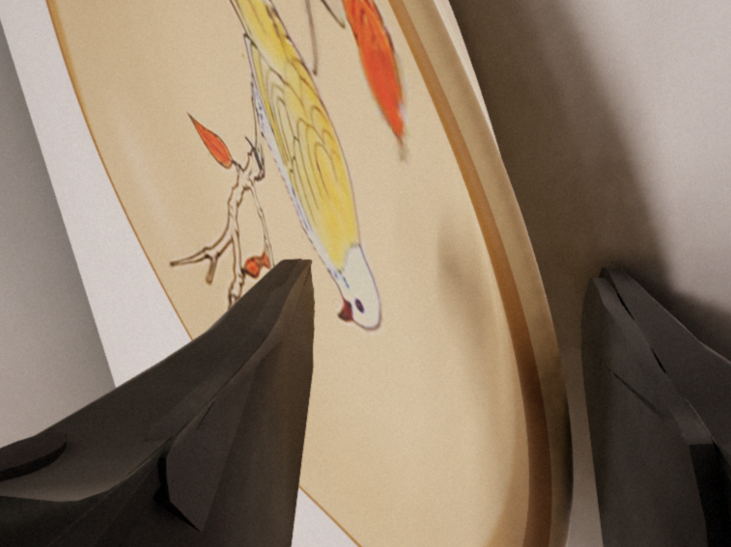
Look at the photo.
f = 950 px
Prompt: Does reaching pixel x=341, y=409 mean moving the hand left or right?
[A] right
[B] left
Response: [B]

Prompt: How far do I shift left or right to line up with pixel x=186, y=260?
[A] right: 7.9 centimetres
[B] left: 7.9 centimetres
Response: [B]

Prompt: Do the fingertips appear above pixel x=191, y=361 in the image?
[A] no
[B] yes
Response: [B]

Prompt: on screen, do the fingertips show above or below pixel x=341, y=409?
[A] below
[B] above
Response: [B]

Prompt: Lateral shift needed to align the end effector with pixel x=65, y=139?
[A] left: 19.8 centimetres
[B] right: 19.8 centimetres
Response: [A]

